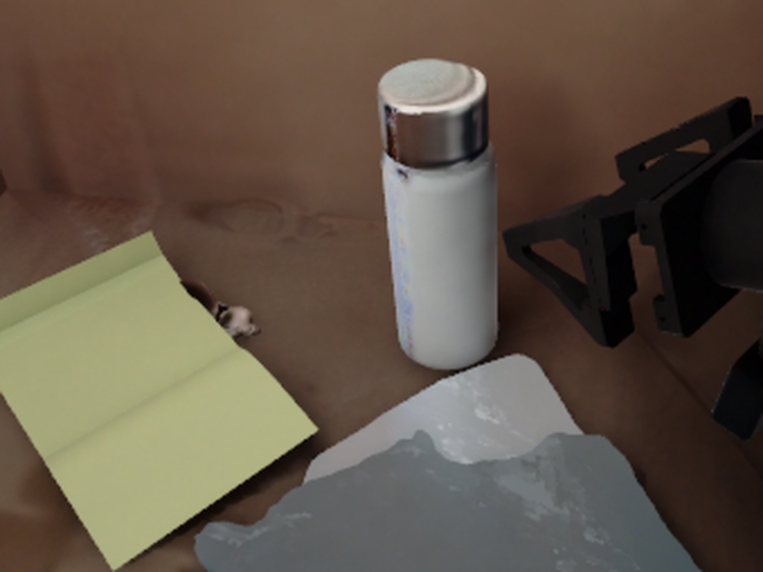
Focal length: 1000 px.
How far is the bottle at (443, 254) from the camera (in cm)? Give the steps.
True size ≈ 6.2 cm
Edges: (392, 254), (496, 254)
Size in pixels = 496 - 392 = 104 px
Distance = focal length · true size / size in pixels = 1000 · 6.2 / 104 = 59.6 cm
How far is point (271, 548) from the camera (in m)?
0.52
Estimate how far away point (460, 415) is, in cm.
60.3
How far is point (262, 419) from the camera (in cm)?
58.2
